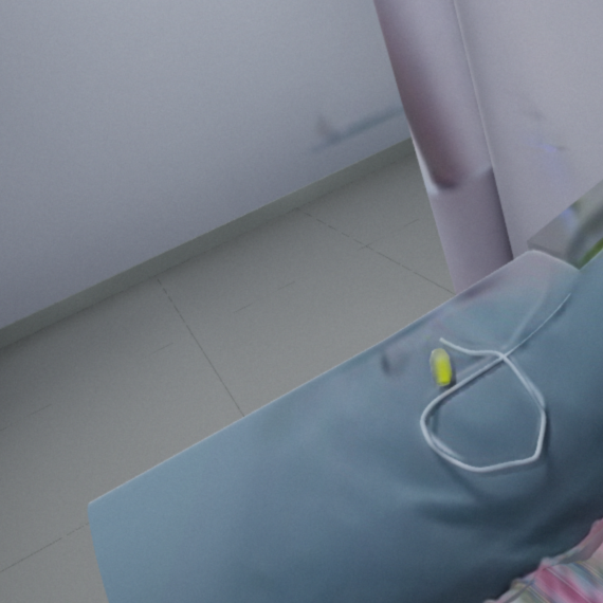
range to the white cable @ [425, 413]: 78 centimetres
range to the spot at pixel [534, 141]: 134 centimetres
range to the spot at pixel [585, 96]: 115 centimetres
